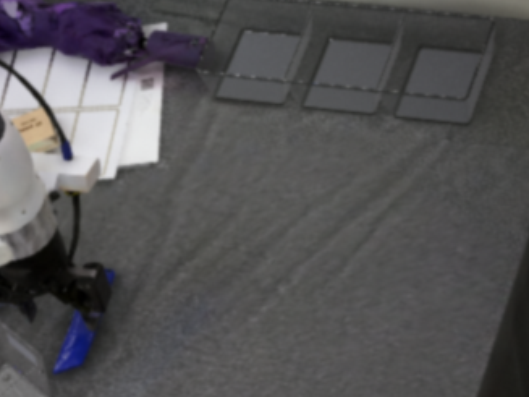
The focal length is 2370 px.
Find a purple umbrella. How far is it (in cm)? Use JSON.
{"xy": [7, 20], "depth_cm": 286.7}
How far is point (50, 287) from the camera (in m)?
2.472
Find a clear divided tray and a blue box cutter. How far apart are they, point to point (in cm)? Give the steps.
Clear divided tray: at (266, 51), depth ≈ 279.1 cm
Blue box cutter: at (78, 331), depth ≈ 258.6 cm
Offset across the image ≈ 38.7 cm
Depth offset = 279.1 − 258.6 = 20.5 cm
Straight-line distance = √(offset across the image² + depth offset²) = √(38.7² + 20.5²) = 43.8 cm
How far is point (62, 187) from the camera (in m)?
2.463
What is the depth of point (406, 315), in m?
2.507
